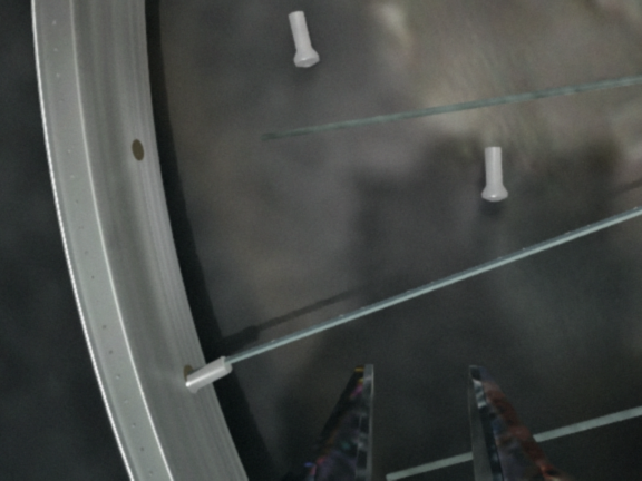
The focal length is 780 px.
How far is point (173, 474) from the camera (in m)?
0.156
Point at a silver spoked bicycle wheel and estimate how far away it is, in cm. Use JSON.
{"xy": [106, 159], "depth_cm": 15.8}
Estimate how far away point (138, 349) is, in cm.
15.7
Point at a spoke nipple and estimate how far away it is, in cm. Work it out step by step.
Pixel: (300, 33)
Edges: (300, 11), (307, 66)
Span in pixels = sqrt((307 - 300)^2 + (66 - 11)^2) = 55 px
True span: about 1.3 cm
Distance from the camera = focal length * true span / span in pixels = 780 * 1.3 / 55 = 18.4 cm
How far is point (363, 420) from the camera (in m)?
0.105
